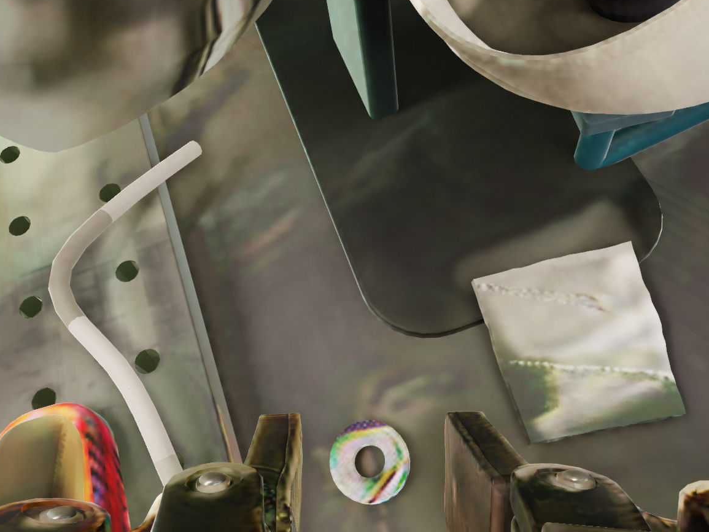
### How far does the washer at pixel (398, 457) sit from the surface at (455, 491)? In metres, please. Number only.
0.041

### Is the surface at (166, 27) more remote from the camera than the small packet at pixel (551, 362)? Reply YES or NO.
NO.

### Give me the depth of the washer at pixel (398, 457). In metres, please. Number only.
0.158

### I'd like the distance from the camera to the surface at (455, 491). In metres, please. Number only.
0.117

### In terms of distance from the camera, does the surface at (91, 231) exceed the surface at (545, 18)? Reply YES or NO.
YES.

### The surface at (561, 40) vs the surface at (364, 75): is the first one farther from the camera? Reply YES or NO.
NO.

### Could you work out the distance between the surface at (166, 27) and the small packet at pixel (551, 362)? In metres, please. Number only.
0.122

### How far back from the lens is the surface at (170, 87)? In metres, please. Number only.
0.079

